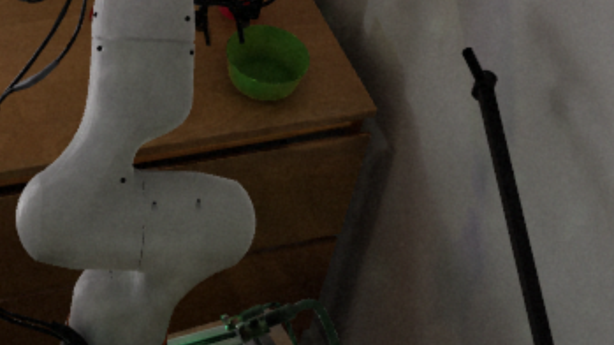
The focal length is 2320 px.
Distance from the surface at (497,257) to the green bowl located at (259,74)? Answer in centimetres.
Answer: The green bowl located at (259,74) and the surface at (497,257) are 44 cm apart.
Calculate the distance from the surface at (51,291) to the surface at (143,277). Answer in centimetres.
Answer: The distance from the surface at (51,291) to the surface at (143,277) is 79 cm.
From the surface at (611,210), how far is the surface at (402,76)? Answer in centimetres.
Answer: The surface at (611,210) and the surface at (402,76) sit about 58 cm from each other.
From the camera, how far is the green bowl located at (259,74)? Answer in centimetres.
Answer: The depth of the green bowl located at (259,74) is 328 cm.
